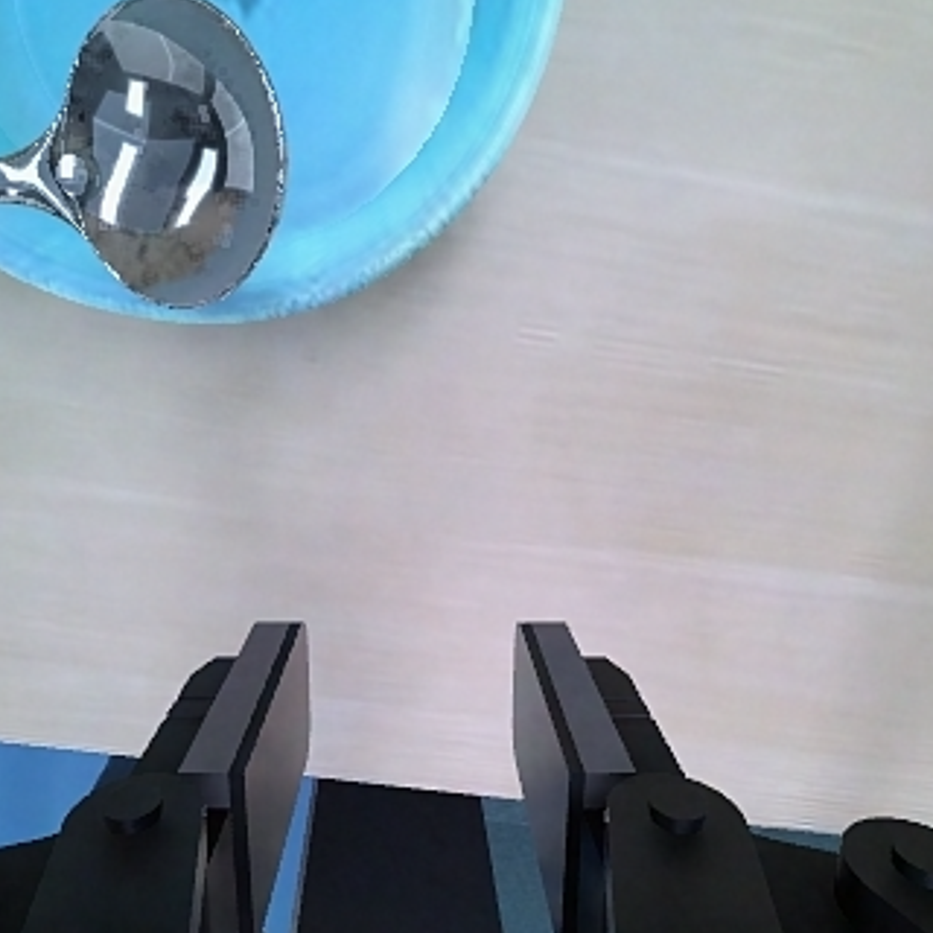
Is the ladle near <179, 214> sitting left or right of the fingertips?
Answer: Relative to my fingers, the ladle near <179, 214> is on my left.
Is the spot at <508, 10> sitting left or right of the fingertips?
Answer: Relative to my fingers, the spot at <508, 10> is on my right.
Is the spot at <893, 537> sitting left or right of the fingertips?
Answer: Relative to my fingers, the spot at <893, 537> is on my right.
What is the up/down distance the TCP must travel in the tool frame to align with the ladle near <179, 214>, in inches?
Answer: In end-effector coordinates, the vertical delta from the gripper's pointing axis to the ladle near <179, 214> is 2.9 in up.
How much more must the gripper move forward for its fingers to be level with the ladle near <179, 214>, in inches?
Answer: For the fingertips to be even with the ladle near <179, 214>, the arm must advance 5.0 in.
